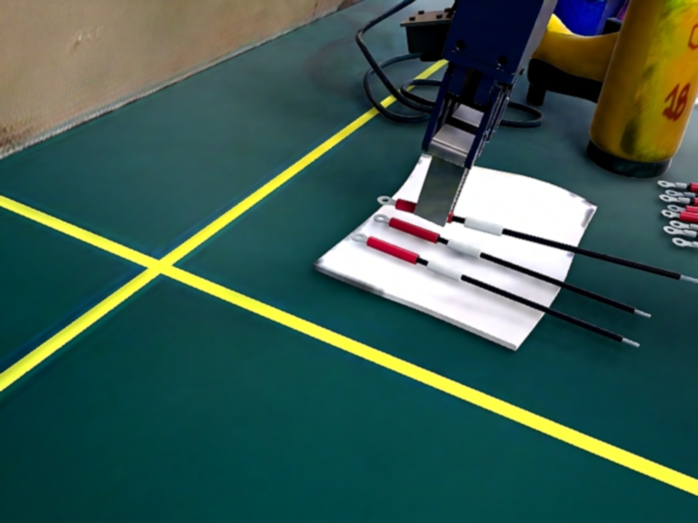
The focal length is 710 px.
At what distance from the camera does the wire at pixel (478, 223) appear, in centimeters?
About 45.9 cm from the camera.
At what distance from the camera does the spot at (673, 178) appear, in centimeters?
About 64.8 cm from the camera.
At what distance from the camera does the black power cord at pixel (400, 95) appear, in centimeters?
About 70.7 cm from the camera.
At what distance from the camera does the spot at (226, 451) appear, in centimeters?
About 35.8 cm from the camera.
At what distance from the camera does the spot at (684, 74) appear, in centimeters?
About 58.3 cm from the camera.
At what distance from the camera does the spot at (83, 192) appear, in centimeters?
About 55.4 cm from the camera.
